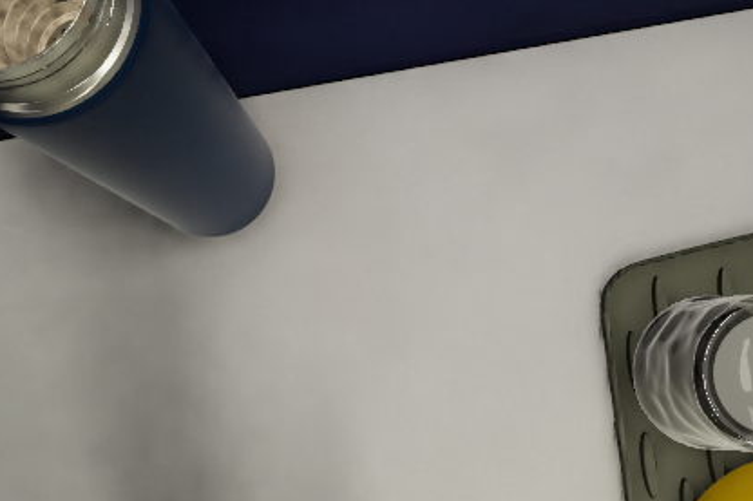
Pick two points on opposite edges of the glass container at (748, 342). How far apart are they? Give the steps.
Actual span ≈ 6.2 cm
Edge pixels: (743, 294), (743, 452)
Apparent span = 452 - 294 = 158 px
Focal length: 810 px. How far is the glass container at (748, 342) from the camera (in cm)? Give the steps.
Depth = focal length × actual span / apparent span = 810 × 6.2 / 158 = 31.8 cm
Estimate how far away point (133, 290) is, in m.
0.406
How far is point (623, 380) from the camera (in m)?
0.395
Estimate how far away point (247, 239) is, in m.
0.405
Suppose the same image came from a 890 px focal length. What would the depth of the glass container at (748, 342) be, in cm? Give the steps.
Depth = focal length × actual span / apparent span = 890 × 6.2 / 158 = 34.9 cm
